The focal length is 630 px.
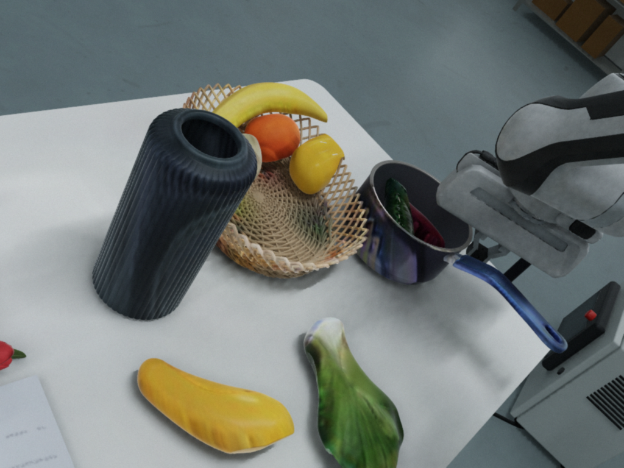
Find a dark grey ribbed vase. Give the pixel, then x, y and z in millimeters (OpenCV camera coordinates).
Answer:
(155,260), at (-138, 23, 552)

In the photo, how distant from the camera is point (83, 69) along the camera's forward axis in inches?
80.17

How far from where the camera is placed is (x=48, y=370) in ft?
1.772

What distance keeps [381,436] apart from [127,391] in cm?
24.6

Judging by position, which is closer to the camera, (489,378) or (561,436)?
(489,378)

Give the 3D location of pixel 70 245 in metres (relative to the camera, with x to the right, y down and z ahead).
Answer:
(-0.245, 0.011, 0.635)

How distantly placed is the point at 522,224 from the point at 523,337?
7.84 inches

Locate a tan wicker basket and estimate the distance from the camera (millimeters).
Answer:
[292,245], 787 millimeters

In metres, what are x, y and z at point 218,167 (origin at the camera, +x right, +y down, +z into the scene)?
(-0.074, -0.053, 0.499)

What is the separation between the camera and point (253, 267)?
0.726 meters

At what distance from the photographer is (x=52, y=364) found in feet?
1.789

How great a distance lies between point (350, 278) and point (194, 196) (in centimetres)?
35.1

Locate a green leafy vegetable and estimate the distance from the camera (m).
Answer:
(370, 420), 0.617 m

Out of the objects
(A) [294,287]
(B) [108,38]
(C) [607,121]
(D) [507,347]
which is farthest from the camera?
(B) [108,38]

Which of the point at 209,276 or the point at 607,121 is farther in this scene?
the point at 209,276

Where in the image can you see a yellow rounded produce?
(311,167)

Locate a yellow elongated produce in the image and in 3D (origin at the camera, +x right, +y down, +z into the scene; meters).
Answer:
(246, 423), at (-0.056, 0.163, 0.539)

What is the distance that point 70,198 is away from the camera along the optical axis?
2.215 feet

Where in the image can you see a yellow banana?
[272,102]

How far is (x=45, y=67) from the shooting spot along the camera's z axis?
1955mm

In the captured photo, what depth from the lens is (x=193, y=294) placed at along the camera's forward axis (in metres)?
0.669

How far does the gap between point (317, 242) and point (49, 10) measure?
180.1 cm

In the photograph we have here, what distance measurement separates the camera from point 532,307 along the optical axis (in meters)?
0.769
